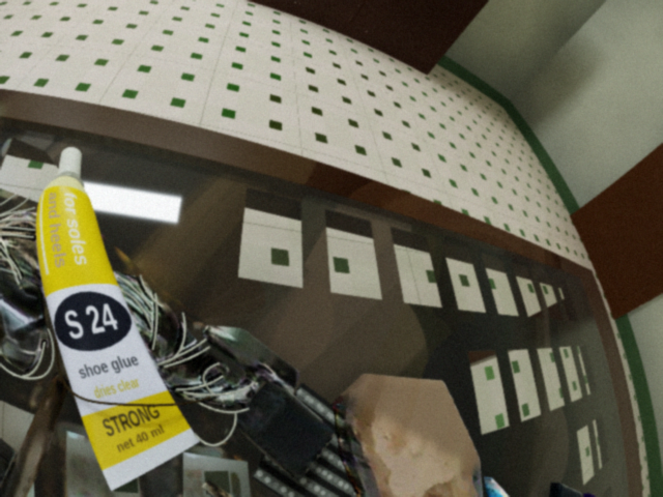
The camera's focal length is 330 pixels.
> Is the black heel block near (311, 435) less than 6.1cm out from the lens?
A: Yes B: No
B
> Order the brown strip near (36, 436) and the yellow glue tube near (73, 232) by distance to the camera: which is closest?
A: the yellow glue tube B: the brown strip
B
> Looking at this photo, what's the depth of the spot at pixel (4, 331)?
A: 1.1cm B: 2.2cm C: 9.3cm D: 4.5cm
C
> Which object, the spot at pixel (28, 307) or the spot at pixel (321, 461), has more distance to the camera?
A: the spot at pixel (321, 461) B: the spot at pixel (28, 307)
A
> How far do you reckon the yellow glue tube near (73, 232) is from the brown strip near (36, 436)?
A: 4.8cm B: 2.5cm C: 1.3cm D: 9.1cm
D
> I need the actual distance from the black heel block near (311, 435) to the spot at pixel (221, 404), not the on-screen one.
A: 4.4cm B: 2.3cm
A
